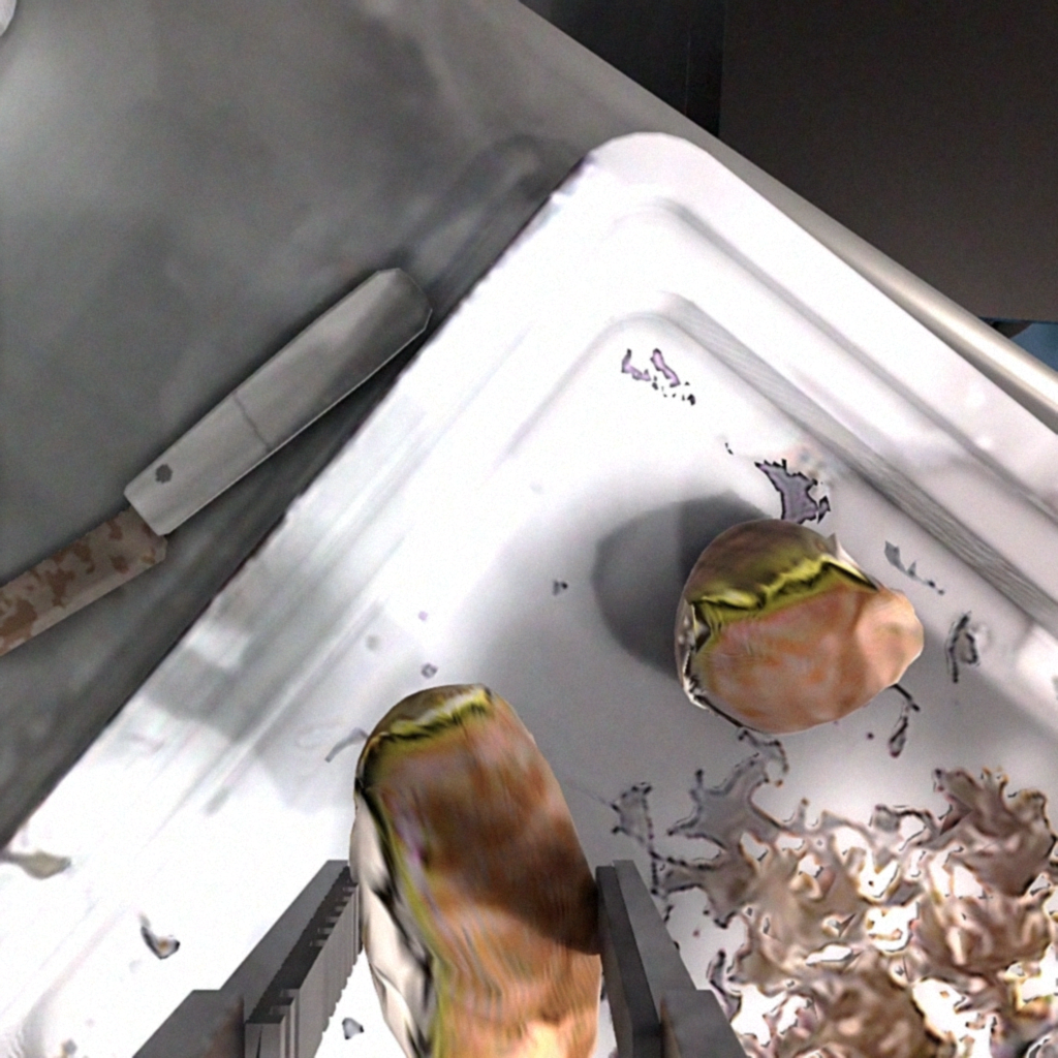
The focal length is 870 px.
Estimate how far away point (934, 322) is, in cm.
23.4
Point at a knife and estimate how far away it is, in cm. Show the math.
Position in the image: (74, 569)
Endpoints: (180, 437), (225, 489)
Span in pixels = √((225 - 180)² + (489 - 437)²) = 69 px
Actual span ≈ 1.8 cm
Depth = focal length × actual span / span in pixels = 870 × 1.8 / 69 = 22.7 cm
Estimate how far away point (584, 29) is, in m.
1.047
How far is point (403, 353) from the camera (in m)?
0.243
